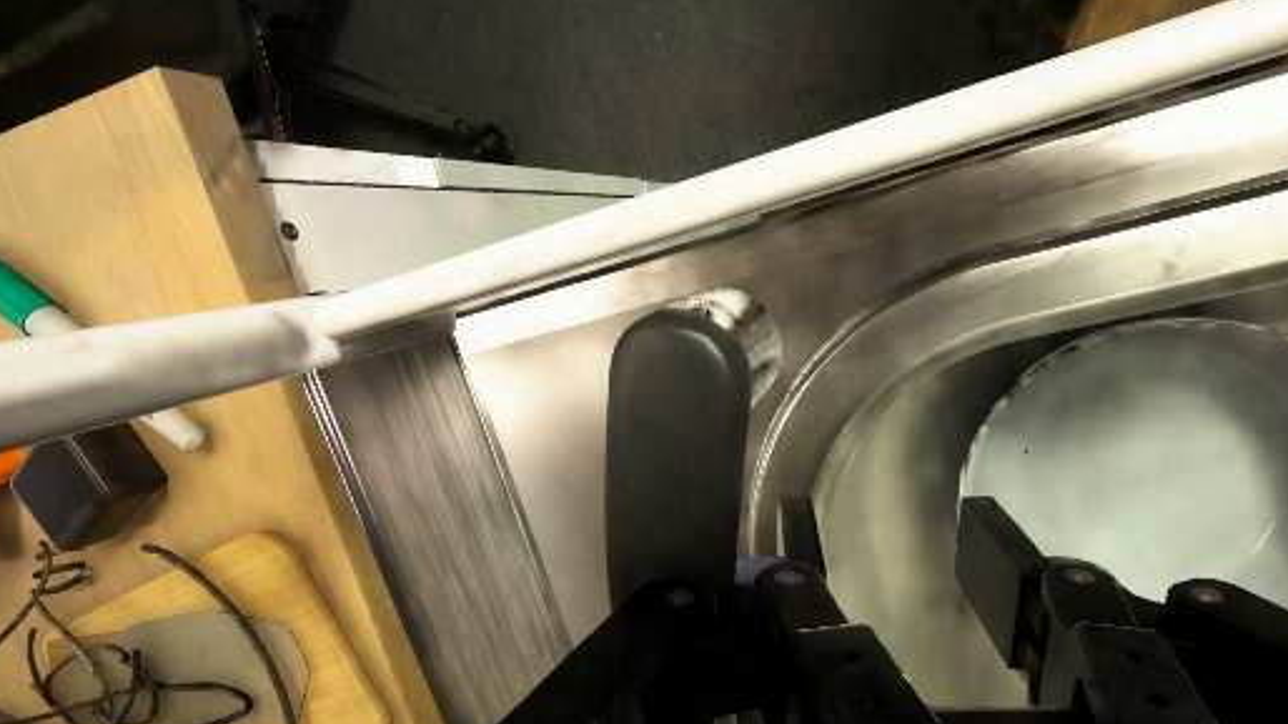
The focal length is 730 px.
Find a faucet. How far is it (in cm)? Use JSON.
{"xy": [662, 484], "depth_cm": 11.7}
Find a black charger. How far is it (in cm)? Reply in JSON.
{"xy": [81, 497], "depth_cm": 31.3}
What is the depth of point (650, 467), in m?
0.12
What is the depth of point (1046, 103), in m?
0.15
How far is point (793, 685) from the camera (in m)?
0.10
